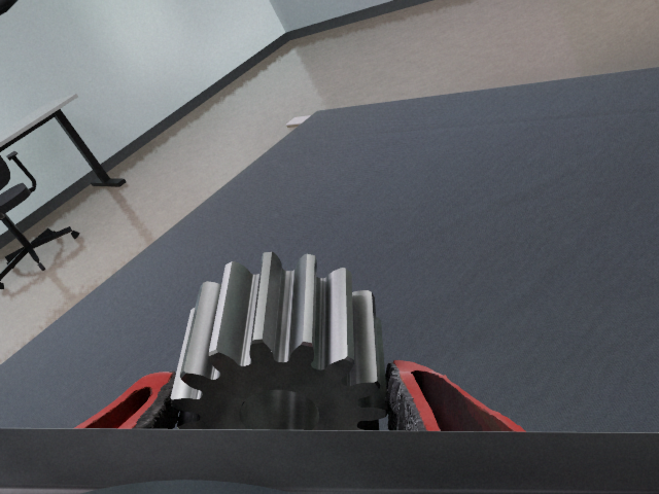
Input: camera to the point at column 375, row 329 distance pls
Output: 13.8 cm
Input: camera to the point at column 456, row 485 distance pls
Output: 5.3 cm
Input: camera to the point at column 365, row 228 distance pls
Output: 68.6 cm
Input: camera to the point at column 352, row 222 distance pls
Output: 71.1 cm
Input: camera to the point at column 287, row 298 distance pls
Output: 13.6 cm
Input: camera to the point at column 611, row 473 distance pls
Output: 5.5 cm
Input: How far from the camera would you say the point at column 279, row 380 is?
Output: 12.6 cm
